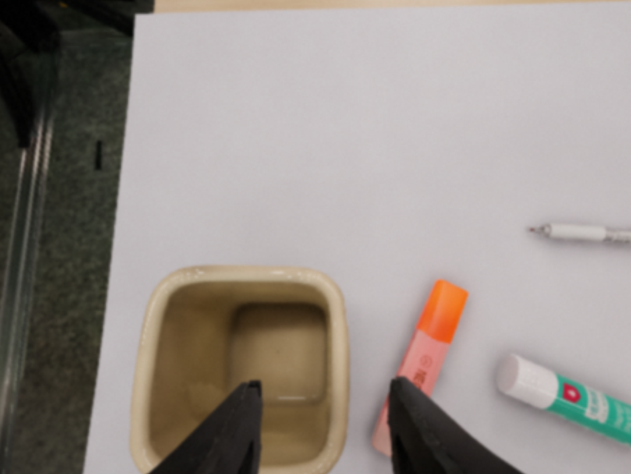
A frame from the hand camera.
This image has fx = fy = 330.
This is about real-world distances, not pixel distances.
Distance of the spot at pixel (431, 299) relative to the spot at pixel (548, 105)? A rough figure will do. Tell me briefly. Answer: Around 20 cm, point to point.
Find the distance between the spot at pixel (393, 170) and the camera. A rough figure will do. Tell me briefly. Answer: The depth is 26 cm.
How much distance lies between the spot at pixel (609, 134) and the spot at pixel (247, 113), point to point? A rough figure will do. Tell me briefly. Answer: ~30 cm
So how far is the spot at pixel (393, 170) from the spot at pixel (562, 158)? A rough figure will do. Tell me briefly. Answer: Roughly 14 cm in a straight line.
At what distance from the camera does the spot at pixel (548, 105) appear? A rough figure will do. Tell me briefly. Answer: Somewhere near 28 cm.
How far does the spot at pixel (247, 113) lie from the point of view of this shot? A rough figure will do. Tell me briefly. Answer: It's about 28 cm away.
